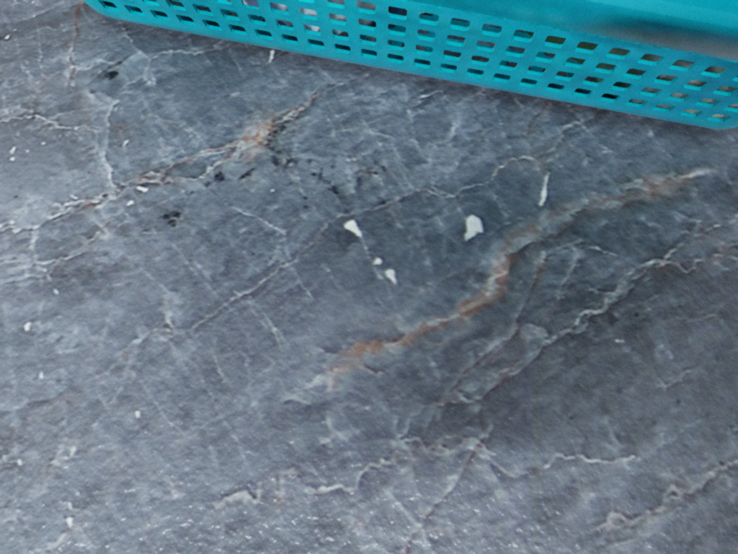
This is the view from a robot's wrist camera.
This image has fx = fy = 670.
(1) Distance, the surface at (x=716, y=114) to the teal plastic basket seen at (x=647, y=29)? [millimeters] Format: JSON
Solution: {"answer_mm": 104}
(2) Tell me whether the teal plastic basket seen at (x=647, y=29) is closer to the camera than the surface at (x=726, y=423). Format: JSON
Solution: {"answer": true}
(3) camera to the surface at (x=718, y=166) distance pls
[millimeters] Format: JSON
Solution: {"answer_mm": 276}
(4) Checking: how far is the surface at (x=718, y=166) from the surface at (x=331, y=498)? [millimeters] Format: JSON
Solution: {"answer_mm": 204}
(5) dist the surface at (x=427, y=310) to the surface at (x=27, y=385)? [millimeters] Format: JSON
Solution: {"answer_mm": 150}
